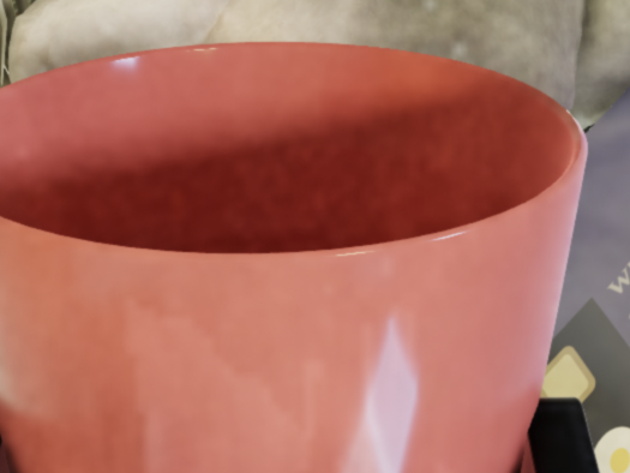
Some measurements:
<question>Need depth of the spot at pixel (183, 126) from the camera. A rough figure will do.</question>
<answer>Approx. 6 inches.</answer>
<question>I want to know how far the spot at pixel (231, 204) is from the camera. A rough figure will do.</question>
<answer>Approx. 6 inches.</answer>
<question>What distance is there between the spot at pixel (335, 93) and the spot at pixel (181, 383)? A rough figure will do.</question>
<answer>Approx. 3 inches.</answer>
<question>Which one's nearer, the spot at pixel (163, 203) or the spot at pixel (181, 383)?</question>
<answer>The spot at pixel (181, 383).</answer>
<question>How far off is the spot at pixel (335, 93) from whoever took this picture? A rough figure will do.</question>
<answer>Approx. 6 inches.</answer>
